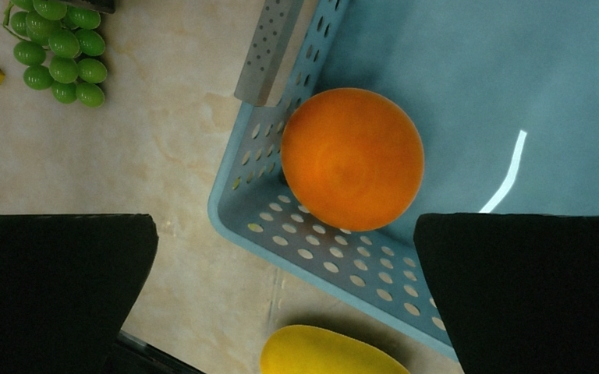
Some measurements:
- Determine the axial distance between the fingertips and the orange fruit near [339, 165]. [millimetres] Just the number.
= 61
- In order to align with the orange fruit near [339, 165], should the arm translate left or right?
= right
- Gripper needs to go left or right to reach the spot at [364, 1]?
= right
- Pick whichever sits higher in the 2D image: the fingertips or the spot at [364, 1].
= the spot at [364, 1]
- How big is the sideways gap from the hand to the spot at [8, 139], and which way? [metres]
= 0.270 to the left
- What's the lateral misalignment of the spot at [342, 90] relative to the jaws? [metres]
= 0.027 to the right
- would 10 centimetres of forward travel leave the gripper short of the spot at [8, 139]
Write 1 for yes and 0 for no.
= 1
